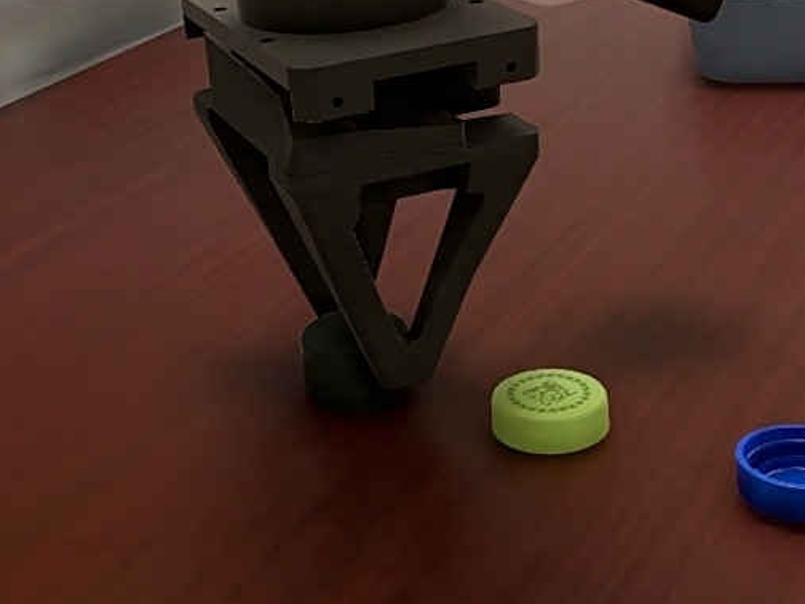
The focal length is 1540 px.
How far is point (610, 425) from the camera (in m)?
0.41
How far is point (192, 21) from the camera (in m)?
0.44
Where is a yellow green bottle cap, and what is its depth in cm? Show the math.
Pixel: (534, 427)
Opposite edges: (492, 411), (608, 411)
Apparent size = 608 - 492 = 116 px
Physical size ≈ 3.0 cm
Depth = focal length * physical size / apparent size = 1540 * 3.0 / 116 = 39.8 cm
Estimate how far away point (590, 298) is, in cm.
48.9
